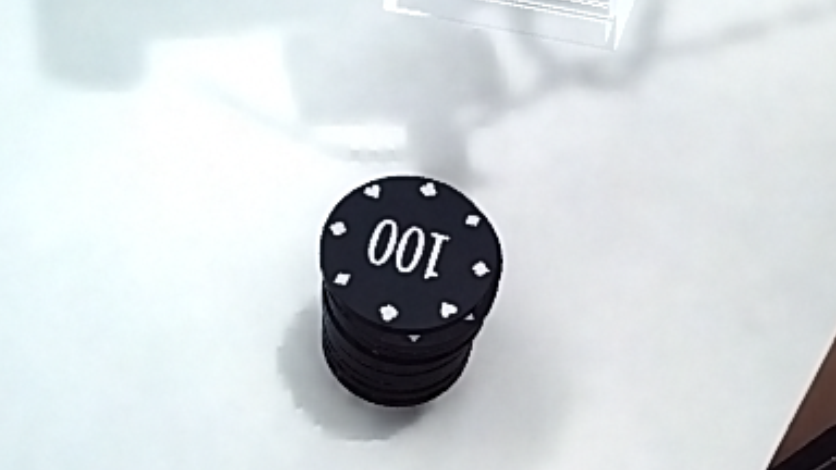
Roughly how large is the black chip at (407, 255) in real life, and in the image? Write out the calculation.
Actual span ≈ 3.8 cm
Edges: (320, 255), (495, 255)
Apparent span = 495 - 320 = 175 px
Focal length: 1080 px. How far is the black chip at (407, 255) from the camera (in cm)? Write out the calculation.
Distance from the camera = focal length · actual span / apparent span = 1080 · 3.8 / 175 = 23.5 cm
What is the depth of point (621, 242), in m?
0.30
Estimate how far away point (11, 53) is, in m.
0.31
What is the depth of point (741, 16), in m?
0.36
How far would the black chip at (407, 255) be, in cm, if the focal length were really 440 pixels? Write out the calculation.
Distance from the camera = focal length · actual span / apparent span = 440 · 3.8 / 175 = 9.6 cm
